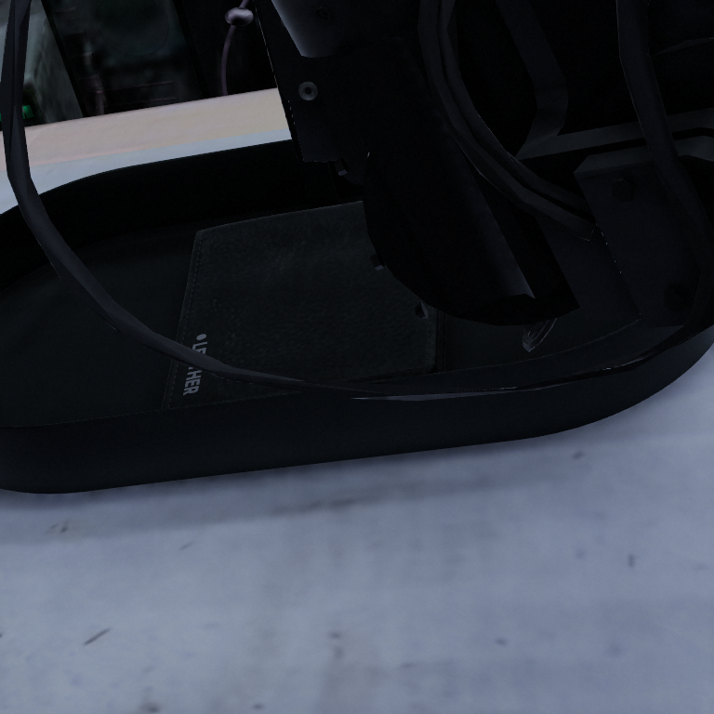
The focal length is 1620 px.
pixel (x=463, y=391) or pixel (x=503, y=378) in front: pixel (x=463, y=391)
pixel (x=228, y=224) or pixel (x=705, y=346) in front: pixel (x=705, y=346)
pixel (x=557, y=176) or pixel (x=117, y=28) in front: pixel (x=557, y=176)
depth of pixel (x=576, y=348): 489 mm
Euclidean distance pixel (x=576, y=348) to pixel (x=705, y=346): 55 mm
